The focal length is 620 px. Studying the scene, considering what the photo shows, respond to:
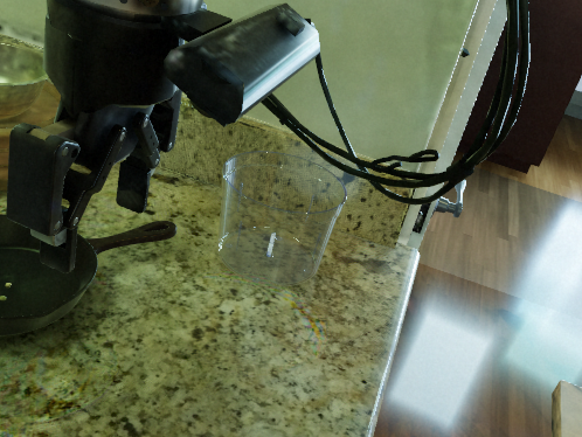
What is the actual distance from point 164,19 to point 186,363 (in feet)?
1.057

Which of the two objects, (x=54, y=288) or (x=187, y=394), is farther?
(x=54, y=288)

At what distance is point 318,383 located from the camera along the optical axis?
569 mm

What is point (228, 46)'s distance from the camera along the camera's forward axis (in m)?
0.314

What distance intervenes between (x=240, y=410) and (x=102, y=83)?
30.0 cm

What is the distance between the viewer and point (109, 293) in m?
0.619

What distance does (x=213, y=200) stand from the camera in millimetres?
818

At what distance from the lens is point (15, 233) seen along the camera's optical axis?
64.2cm

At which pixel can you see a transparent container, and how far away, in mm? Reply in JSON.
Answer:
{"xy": [271, 205], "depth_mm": 757}

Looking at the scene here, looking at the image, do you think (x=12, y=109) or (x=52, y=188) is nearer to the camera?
(x=52, y=188)

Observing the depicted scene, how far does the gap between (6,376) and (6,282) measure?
11.8 centimetres

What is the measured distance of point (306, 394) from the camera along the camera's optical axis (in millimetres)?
554

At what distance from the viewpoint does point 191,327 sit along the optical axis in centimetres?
60.0

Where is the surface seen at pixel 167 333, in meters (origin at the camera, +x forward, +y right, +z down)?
(0.587, -0.115, 0.108)

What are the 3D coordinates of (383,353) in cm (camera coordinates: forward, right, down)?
(62.4, 9.5, 13.8)

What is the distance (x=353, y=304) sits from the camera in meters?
0.686

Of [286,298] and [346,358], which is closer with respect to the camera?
[346,358]

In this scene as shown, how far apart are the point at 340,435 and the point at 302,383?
64 millimetres
